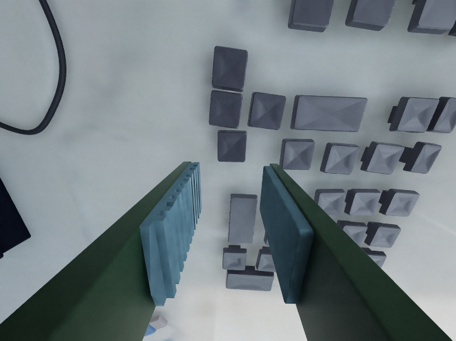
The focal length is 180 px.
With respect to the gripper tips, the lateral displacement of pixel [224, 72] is 0.1 inches to the left.
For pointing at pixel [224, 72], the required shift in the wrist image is up.
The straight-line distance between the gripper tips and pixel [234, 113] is 1.5 inches.
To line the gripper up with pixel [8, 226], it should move 5.7 inches to the left and 1.5 inches down.
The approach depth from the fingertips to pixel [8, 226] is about 0.8 inches.
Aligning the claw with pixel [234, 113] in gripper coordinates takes 0.1 inches to the right and 1.3 inches up.
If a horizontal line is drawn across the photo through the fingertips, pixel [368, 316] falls below it.
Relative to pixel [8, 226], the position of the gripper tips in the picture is higher.
